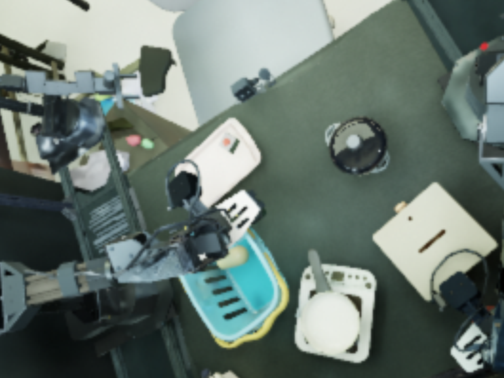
- Do you know how wide the dark pot lid is in centimeters? Roughly is fine. Write numbers in words.
- twelve centimetres
- Which sits further from the lens, the white tray at (215, 175) or the beige frying pan?
- the white tray
